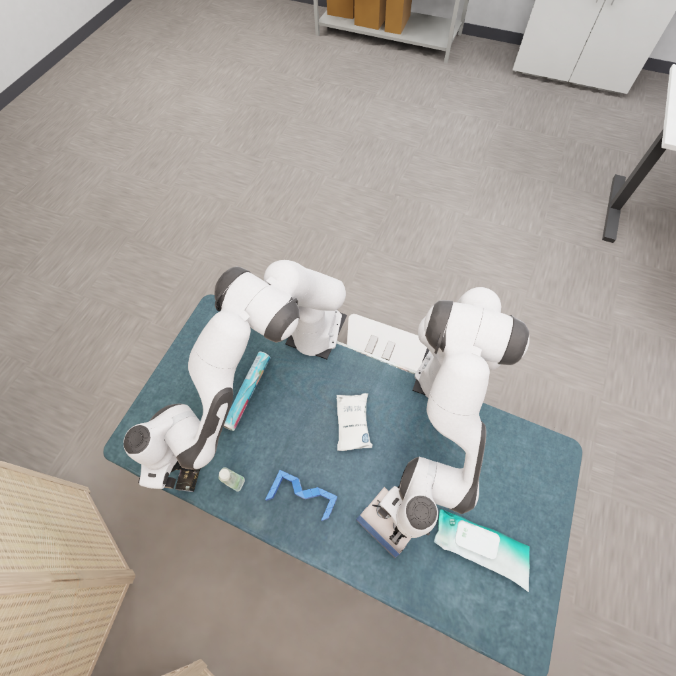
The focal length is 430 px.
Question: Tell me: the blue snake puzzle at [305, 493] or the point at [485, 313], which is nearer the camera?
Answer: point at [485, 313]

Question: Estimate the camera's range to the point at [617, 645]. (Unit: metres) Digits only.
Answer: 1.80

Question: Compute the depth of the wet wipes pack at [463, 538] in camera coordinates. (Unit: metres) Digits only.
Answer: 1.29

